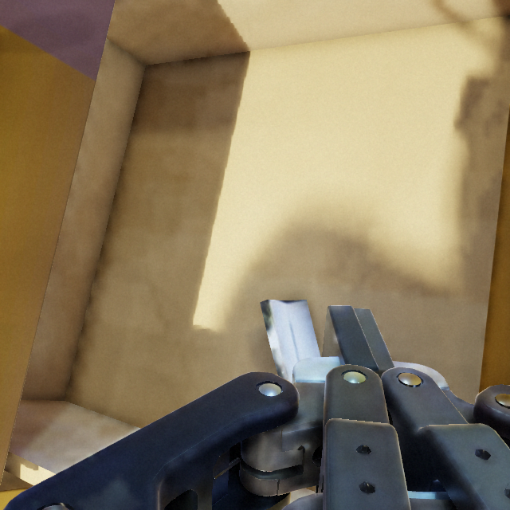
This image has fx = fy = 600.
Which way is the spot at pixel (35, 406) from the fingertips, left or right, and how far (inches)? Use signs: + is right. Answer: -7.6
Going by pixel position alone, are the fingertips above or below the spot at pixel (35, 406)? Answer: above
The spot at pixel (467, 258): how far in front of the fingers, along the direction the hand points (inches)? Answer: 6.9
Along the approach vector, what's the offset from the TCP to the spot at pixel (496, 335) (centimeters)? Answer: 1.2
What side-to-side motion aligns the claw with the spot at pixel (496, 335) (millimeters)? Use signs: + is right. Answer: 48
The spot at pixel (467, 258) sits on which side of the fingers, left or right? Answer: right
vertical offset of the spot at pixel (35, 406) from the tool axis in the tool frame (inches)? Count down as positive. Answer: 7.0
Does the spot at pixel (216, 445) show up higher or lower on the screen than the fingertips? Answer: lower
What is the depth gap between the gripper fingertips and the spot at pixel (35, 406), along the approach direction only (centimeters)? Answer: 24.3
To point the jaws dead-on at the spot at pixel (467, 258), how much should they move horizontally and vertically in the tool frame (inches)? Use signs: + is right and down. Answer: (3.9, 1.4)
